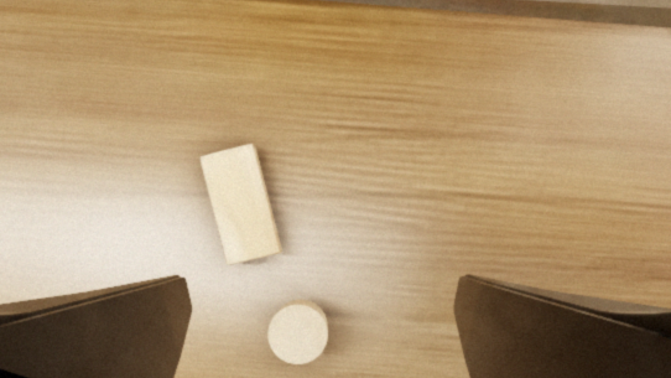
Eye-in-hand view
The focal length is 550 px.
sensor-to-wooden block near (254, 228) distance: 291 mm
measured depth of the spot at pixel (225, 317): 300 mm
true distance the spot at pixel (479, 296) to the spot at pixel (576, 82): 250 mm
